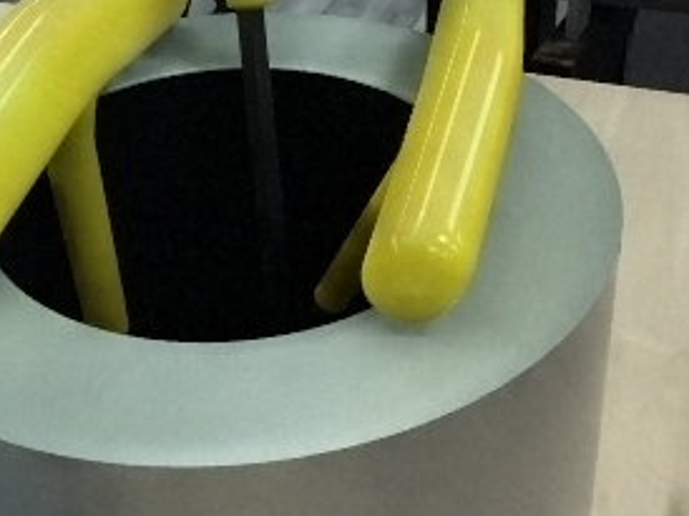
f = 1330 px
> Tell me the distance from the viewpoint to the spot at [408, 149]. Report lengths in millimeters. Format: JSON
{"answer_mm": 154}
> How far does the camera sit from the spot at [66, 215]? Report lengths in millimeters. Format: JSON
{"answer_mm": 183}
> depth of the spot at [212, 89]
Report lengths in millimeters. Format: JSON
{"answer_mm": 200}
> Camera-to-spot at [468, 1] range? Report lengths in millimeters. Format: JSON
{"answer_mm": 179}
